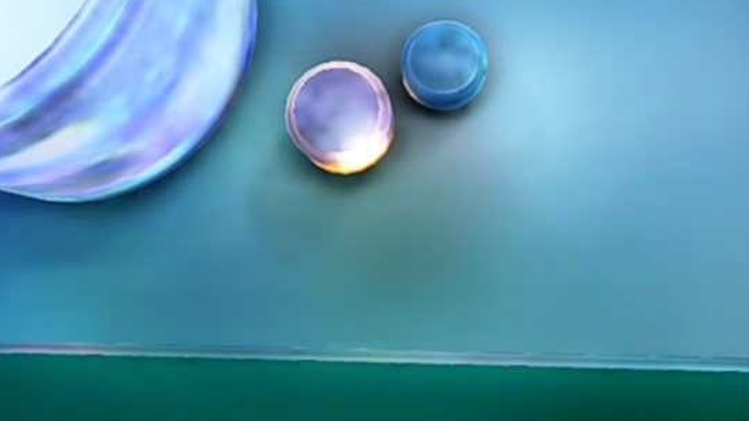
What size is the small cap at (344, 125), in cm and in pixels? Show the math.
Actual span ~ 3.4 cm
Edge pixels: (315, 67), (365, 168)
Apparent span = sqrt((365 - 315)**2 + (168 - 67)**2) = 113 px
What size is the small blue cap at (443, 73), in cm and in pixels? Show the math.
Actual span ~ 2.7 cm
Edge pixels: (443, 21), (443, 110)
Apparent span = 110 - 21 = 89 px
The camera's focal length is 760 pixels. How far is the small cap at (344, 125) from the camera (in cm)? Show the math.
Distance = focal length * actual span / apparent span = 760 * 3.4 / 113 = 22.9 cm
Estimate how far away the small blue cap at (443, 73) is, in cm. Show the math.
Distance = focal length * actual span / apparent span = 760 * 2.7 / 89 = 23.1 cm
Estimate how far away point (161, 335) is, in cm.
24.2
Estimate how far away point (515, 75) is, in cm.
23.8
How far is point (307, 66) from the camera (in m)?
0.248
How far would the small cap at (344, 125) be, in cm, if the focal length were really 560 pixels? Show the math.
Distance = focal length * actual span / apparent span = 560 * 3.4 / 113 = 16.8 cm
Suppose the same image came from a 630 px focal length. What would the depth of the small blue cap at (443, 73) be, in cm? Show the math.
Distance = focal length * actual span / apparent span = 630 * 2.7 / 89 = 19.1 cm
